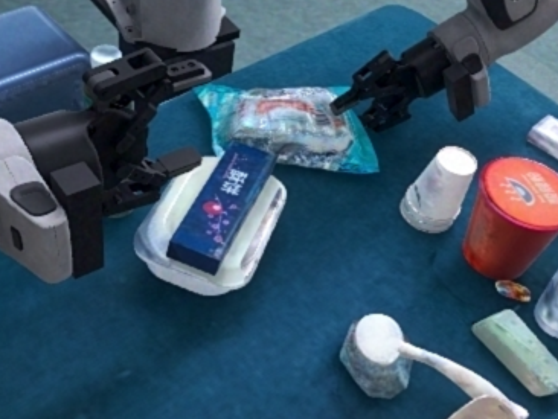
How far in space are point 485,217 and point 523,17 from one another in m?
0.287

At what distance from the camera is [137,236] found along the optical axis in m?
0.745

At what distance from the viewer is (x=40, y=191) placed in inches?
18.14

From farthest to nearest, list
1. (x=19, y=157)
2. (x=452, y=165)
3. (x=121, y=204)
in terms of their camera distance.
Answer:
(x=452, y=165) > (x=121, y=204) > (x=19, y=157)

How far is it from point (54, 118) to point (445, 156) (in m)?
0.518

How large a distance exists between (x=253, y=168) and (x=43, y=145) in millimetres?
330

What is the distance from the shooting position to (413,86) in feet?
3.214

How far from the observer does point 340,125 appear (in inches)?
37.74

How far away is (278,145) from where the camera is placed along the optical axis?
938 mm

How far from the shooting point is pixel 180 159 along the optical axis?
619 millimetres

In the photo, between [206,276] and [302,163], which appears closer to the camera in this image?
[206,276]

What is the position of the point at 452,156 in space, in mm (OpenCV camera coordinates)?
(217, -67, 865)

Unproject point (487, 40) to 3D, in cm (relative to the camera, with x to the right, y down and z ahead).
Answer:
(28.0, -22.7, 93.7)

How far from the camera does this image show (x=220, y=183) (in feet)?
2.506

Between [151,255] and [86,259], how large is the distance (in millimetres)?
229

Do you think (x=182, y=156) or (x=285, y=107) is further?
(x=285, y=107)

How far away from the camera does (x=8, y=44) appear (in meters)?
1.008

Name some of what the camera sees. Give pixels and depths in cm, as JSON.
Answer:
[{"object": "light green box", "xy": [519, 343], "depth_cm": 77.1}, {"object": "paper cup", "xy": [455, 169], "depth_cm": 84.8}, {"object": "dark blue box", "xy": [252, 165], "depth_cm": 79.1}]
